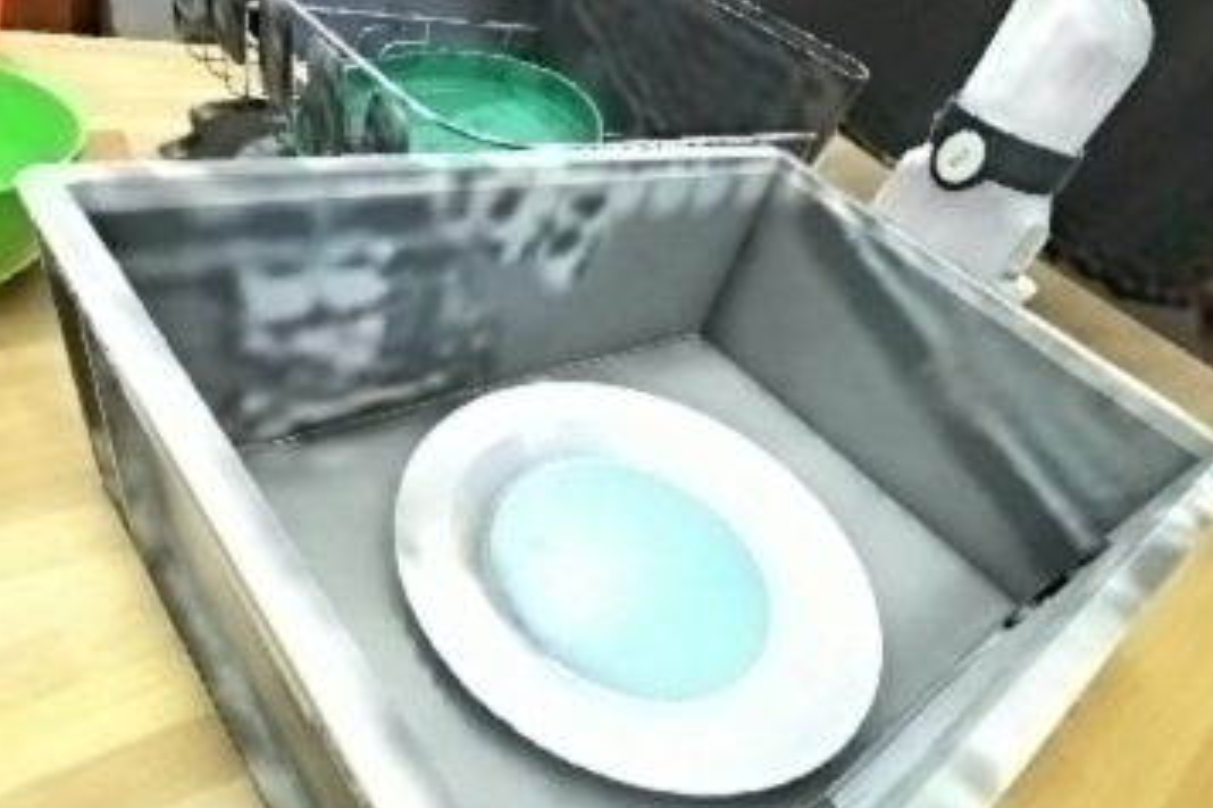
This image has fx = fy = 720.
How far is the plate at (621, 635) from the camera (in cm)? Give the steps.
Physical span ≈ 22.3 cm
Edges: (405, 473), (869, 705)
Apparent span = √((869 − 405)² + (705 − 473)²) = 519 px
Distance = focal length × physical span ÷ apparent span = 720 × 22.3 ÷ 519 = 30.9 cm
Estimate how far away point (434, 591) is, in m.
0.286
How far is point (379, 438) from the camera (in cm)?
36.1
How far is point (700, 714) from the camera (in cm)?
29.6
